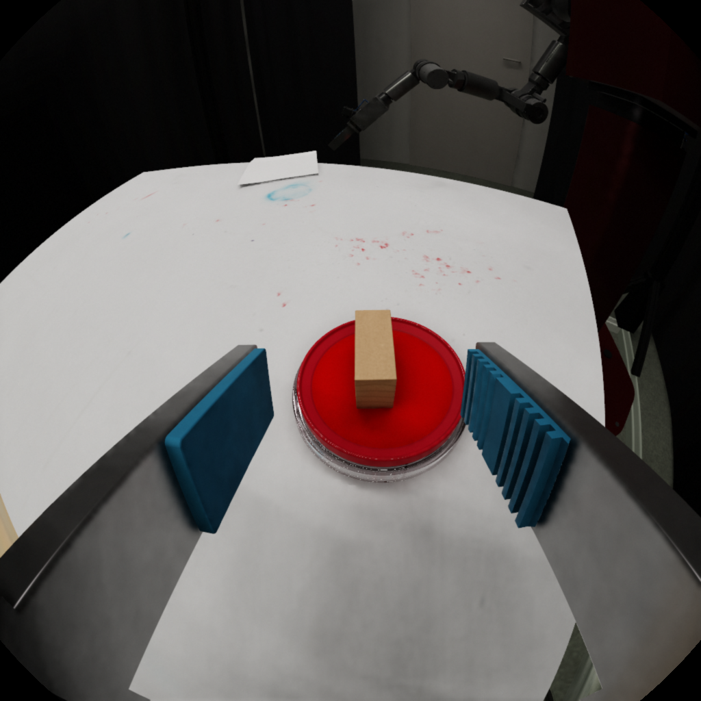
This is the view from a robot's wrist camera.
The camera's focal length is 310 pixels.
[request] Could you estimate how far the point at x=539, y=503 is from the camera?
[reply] The point at x=539, y=503 sits about 42 mm away.
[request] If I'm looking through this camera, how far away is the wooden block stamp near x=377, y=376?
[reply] 109 mm from the camera.
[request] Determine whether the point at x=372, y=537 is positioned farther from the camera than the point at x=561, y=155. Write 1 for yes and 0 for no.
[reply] 0
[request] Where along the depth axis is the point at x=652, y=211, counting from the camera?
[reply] About 296 mm from the camera.
